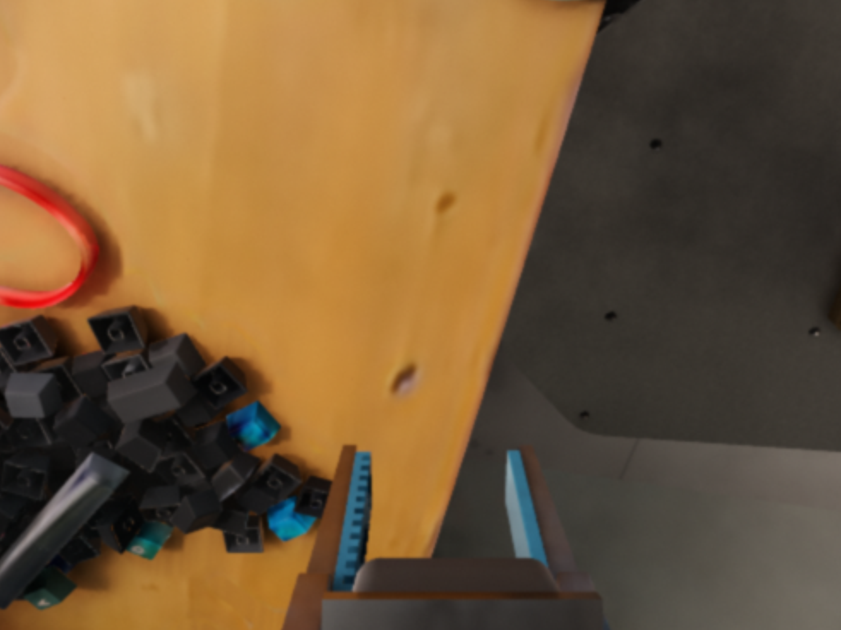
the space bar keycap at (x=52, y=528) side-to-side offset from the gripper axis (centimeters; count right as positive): -16.4
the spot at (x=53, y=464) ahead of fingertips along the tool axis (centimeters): 10.7
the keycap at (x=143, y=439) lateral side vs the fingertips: left
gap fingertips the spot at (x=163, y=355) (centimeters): 14.6
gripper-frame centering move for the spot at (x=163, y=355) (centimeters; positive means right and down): -11.0, 1.1
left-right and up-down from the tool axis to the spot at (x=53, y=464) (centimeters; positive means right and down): -16.9, 7.0
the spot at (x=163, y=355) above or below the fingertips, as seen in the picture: above
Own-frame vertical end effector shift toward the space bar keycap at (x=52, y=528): down
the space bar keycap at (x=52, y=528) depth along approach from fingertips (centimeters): 9.1
